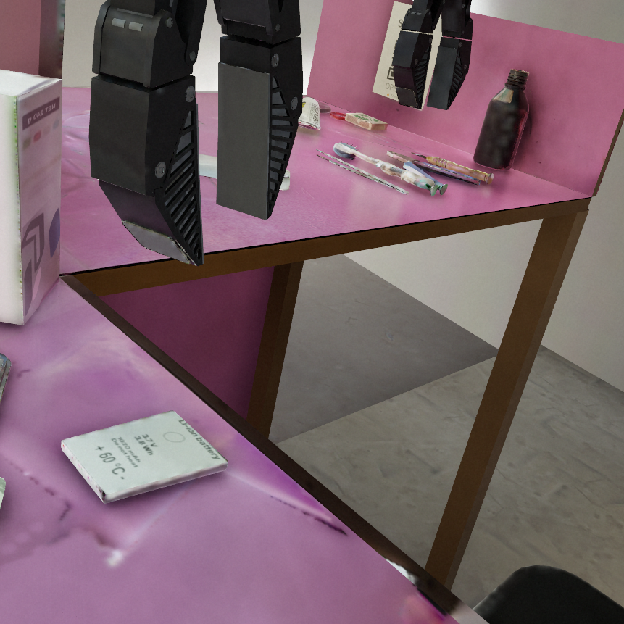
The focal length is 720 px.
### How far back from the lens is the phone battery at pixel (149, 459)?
About 273 millimetres.

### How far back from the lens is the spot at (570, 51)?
About 881 millimetres.

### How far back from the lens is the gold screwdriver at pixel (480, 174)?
About 845 millimetres.

